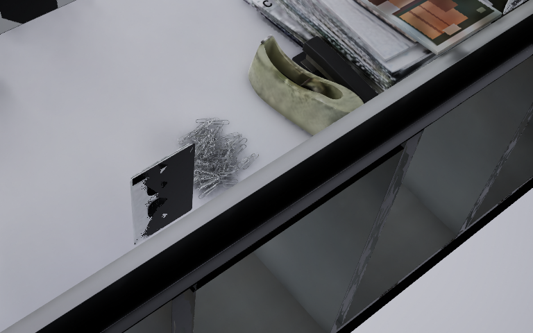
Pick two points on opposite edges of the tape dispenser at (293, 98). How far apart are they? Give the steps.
Physical size ≈ 7.1 cm
Edges: (282, 115), (311, 73)
Size in pixels = √((311 − 282)² + (115 − 73)²) = 51 px
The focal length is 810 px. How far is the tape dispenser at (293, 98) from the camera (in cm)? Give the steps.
Distance = focal length × physical size / size in pixels = 810 × 7.1 / 51 = 112.8 cm
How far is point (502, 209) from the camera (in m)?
2.13
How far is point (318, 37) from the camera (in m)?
1.15
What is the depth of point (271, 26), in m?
1.23
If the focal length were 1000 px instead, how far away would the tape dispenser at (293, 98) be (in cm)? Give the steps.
Distance = focal length × physical size / size in pixels = 1000 × 7.1 / 51 = 139.2 cm
